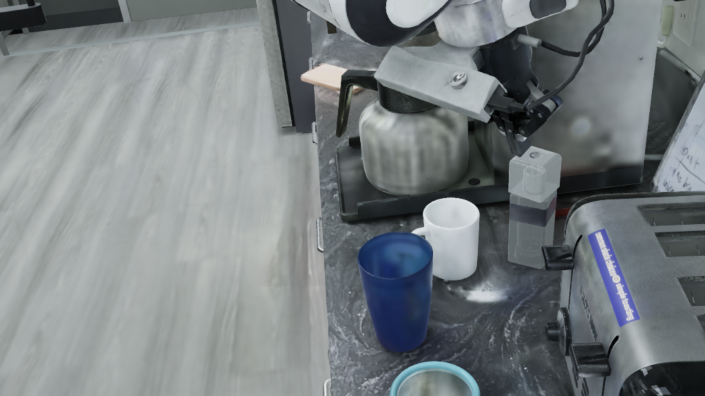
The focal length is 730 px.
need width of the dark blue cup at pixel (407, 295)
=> 8 centimeters.
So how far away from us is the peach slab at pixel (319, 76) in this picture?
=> 152 centimeters.
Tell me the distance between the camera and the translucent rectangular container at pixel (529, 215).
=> 91 centimeters.
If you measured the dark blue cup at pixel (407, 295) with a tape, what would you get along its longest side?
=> 14 centimeters.
